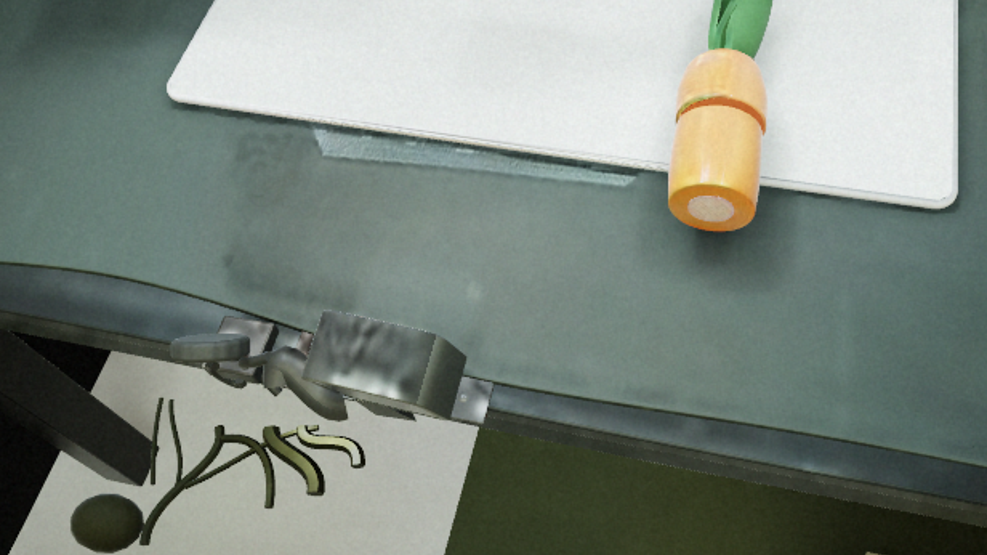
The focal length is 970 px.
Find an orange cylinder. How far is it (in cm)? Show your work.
Position in the image: (712, 146)
Edge pixels: (710, 230), (719, 106)
Size in the image = sqrt((719 - 710)**2 + (230 - 106)**2) = 124 px
Actual size ~ 5.0 cm
Distance = focal length * actual size / size in the image = 970 * 5.0 / 124 = 39.1 cm
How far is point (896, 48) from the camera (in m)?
0.44
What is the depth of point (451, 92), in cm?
44.9
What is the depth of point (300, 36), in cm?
47.7
